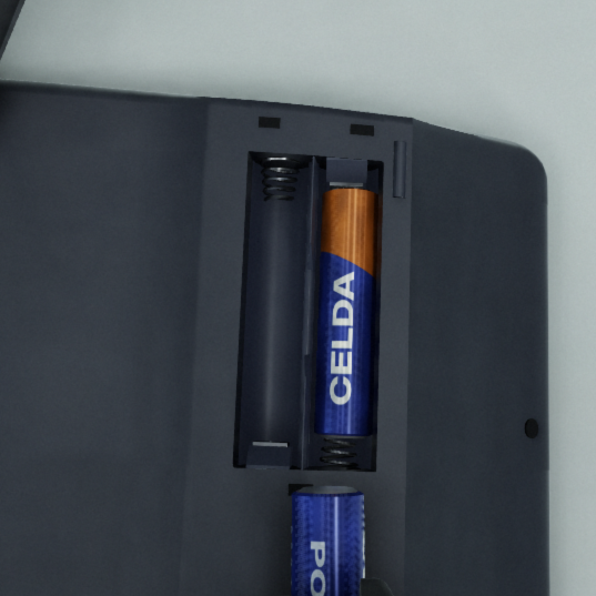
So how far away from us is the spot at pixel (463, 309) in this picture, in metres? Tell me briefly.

0.150 meters.

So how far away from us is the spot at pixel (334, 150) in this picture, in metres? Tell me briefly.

About 0.143 meters from the camera.

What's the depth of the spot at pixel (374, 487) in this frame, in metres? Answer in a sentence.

Its depth is about 0.135 meters.

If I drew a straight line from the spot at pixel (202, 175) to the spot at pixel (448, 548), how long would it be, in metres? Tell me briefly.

Around 0.078 meters.

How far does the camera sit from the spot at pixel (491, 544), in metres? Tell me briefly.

0.149 meters.

